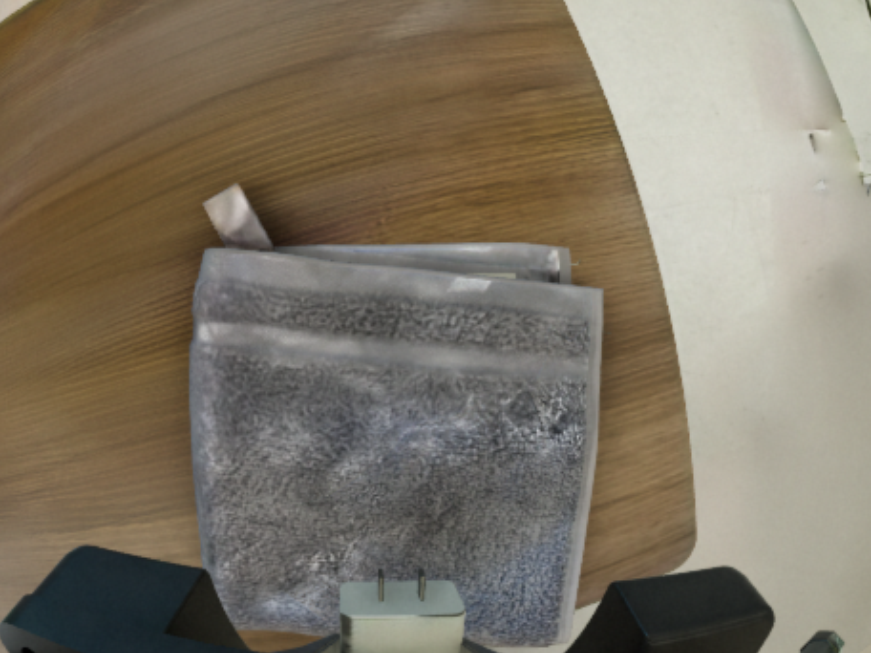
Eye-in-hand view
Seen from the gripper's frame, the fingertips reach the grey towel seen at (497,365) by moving 4.0cm to the right, 7.5cm up and 7.5cm forward.
